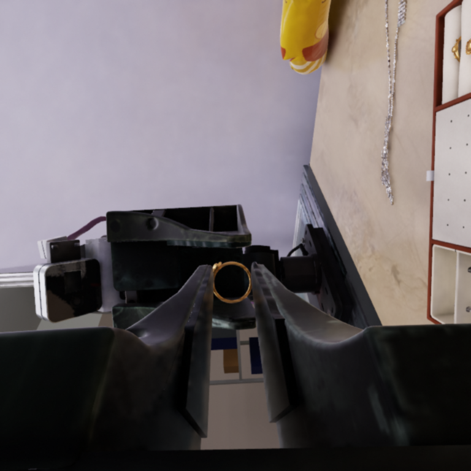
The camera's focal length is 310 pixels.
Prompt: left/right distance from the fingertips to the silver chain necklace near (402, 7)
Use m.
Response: Right by 0.163m

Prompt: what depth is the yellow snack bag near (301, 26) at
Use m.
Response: 0.406m

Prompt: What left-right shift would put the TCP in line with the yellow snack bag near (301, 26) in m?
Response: Right by 0.102m

